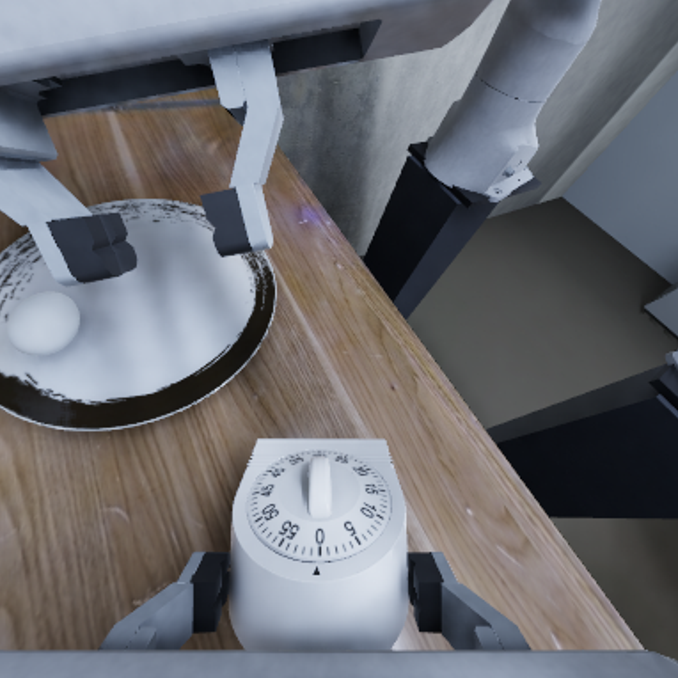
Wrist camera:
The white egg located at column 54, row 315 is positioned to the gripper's left.
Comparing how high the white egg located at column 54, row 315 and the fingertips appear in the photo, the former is higher.
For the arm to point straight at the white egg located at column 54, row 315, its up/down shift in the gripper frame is 105 mm up.
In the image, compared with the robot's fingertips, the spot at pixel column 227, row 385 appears higher.
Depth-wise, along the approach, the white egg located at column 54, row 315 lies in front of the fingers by 111 mm.
